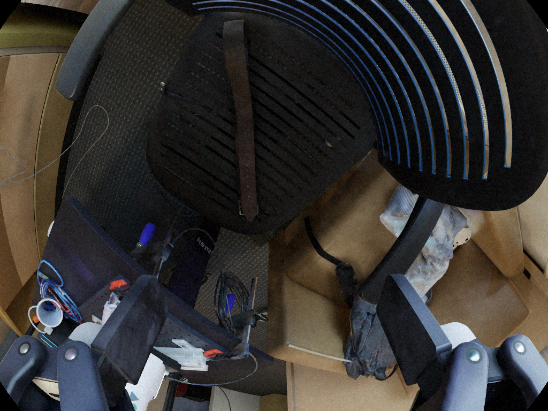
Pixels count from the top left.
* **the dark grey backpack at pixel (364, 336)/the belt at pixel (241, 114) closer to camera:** belt
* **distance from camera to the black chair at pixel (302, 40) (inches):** 15.6
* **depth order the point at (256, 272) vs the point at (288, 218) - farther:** point at (256, 272)
